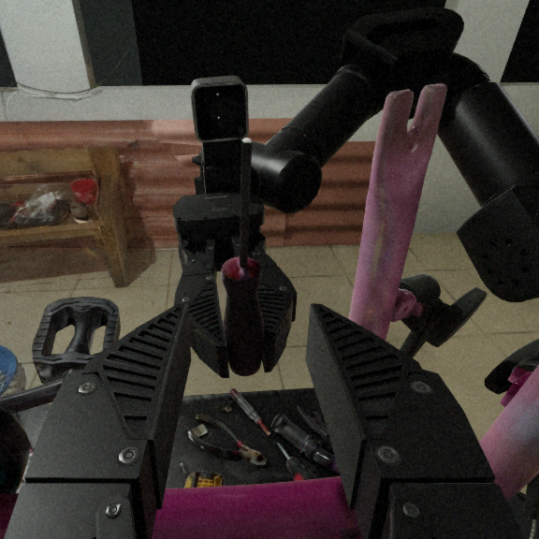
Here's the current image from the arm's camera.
### How far apart sideways are the gripper tips and the spot at (254, 242), and in what direction?
1.0 centimeters to the right.

### How big is the gap between the gripper tips and the spot at (53, 371)?
Approximately 20.3 centimeters.

### Would a 40 centimeters advance of the TCP along its approach vector fall short of the spot at (254, 242)? (Y/N)
N.

